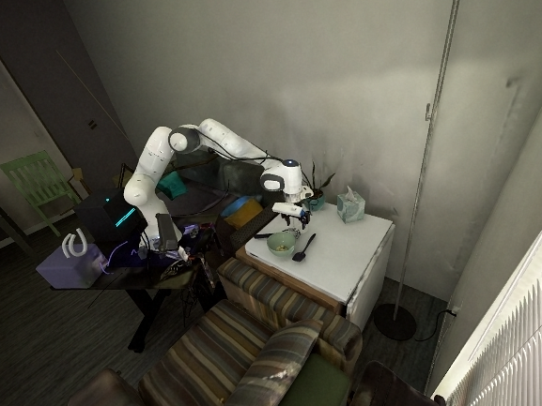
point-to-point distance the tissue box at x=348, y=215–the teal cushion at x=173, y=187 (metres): 1.74
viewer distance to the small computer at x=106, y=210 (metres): 1.33
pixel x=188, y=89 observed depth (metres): 2.24
